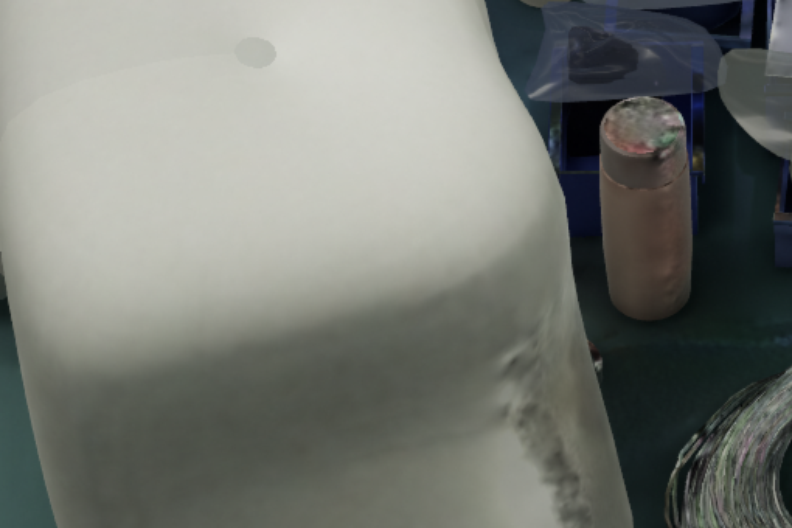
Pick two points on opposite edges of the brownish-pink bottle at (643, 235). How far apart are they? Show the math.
Real span ≈ 7.0 cm
Opposite edges: (602, 237), (692, 234)
Span in pixels = √((692 - 602)² + (237 - 234)²) = 90 px
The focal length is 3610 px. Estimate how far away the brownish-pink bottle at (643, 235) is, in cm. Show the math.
Depth = focal length × real span / span in pixels = 3610 × 7.0 / 90 = 280.8 cm
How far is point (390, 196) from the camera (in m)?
2.402
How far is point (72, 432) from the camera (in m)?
2.435
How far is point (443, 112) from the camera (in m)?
2.448
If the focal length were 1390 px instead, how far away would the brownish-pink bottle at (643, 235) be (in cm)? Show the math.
Depth = focal length × real span / span in pixels = 1390 × 7.0 / 90 = 108.1 cm
